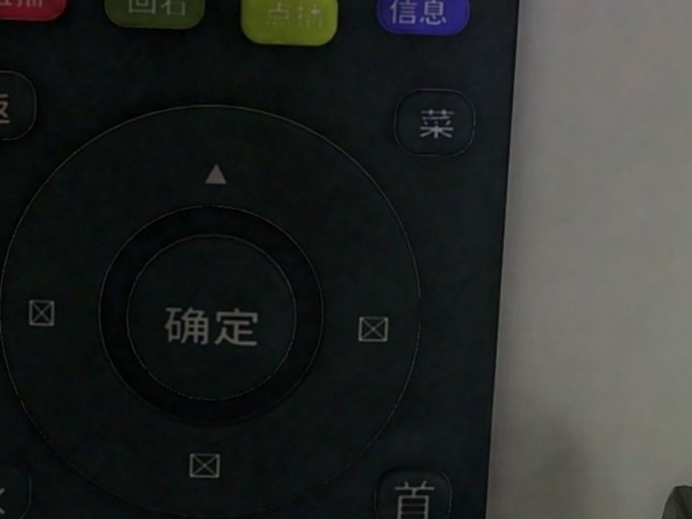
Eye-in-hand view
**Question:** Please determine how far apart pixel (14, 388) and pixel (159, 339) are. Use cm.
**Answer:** Somewhere around 1.2 cm.

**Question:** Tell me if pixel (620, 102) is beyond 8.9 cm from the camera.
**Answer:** Yep

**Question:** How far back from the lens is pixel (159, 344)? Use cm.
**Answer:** I'd say 10.3 cm.

